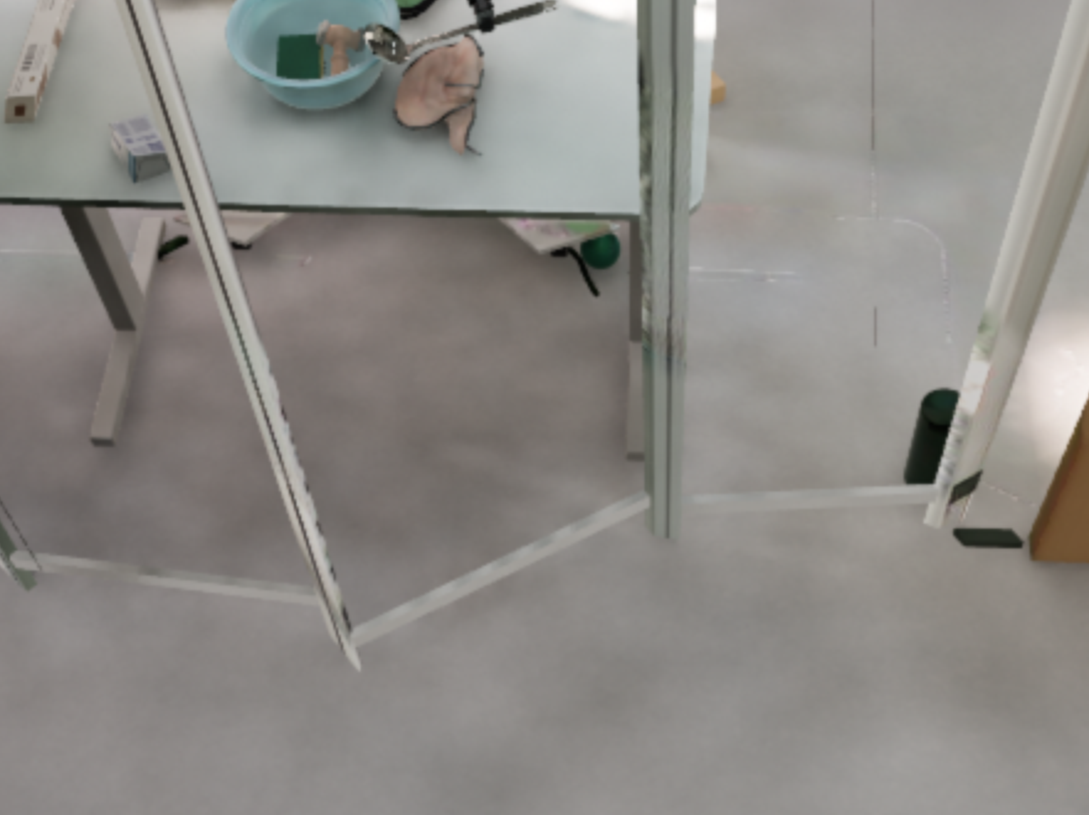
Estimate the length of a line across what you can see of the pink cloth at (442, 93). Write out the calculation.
Real size ≈ 11.8 cm
Opposite edges: (398, 92), (473, 95)
Size in pixels = √((473 - 398)² + (95 - 92)²) = 75 px
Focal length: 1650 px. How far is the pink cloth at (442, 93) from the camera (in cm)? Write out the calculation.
Depth = focal length × real size / size in pixels = 1650 × 11.8 / 75 = 259.6 cm
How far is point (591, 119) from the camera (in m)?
2.446
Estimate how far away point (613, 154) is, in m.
2.408
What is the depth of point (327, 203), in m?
2.376
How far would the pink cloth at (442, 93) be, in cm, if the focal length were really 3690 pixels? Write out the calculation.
Depth = focal length × real size / size in pixels = 3690 × 11.8 / 75 = 580.6 cm
